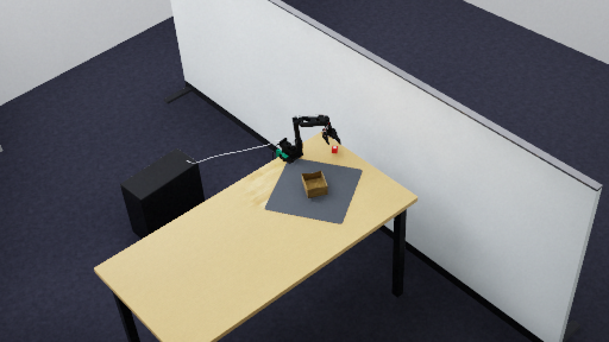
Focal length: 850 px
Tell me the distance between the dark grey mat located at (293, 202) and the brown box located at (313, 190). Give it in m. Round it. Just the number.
0.1
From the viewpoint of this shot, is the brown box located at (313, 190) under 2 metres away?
no
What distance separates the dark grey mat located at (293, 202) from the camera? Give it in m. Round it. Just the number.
4.2
